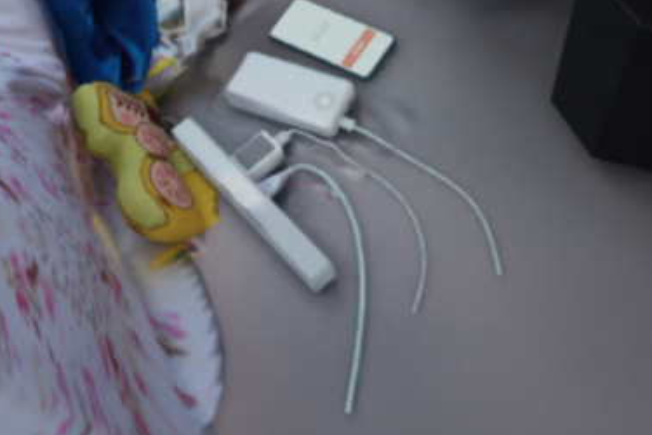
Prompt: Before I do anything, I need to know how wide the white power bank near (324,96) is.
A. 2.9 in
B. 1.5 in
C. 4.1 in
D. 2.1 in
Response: A.

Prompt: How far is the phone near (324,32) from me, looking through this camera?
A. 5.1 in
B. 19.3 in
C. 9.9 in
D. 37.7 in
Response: D.

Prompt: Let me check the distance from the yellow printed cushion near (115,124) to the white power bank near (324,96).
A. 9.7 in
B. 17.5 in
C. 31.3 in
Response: A.

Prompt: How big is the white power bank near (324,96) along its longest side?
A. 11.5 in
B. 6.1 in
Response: B.

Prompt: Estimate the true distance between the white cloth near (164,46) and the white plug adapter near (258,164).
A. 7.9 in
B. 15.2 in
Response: A.

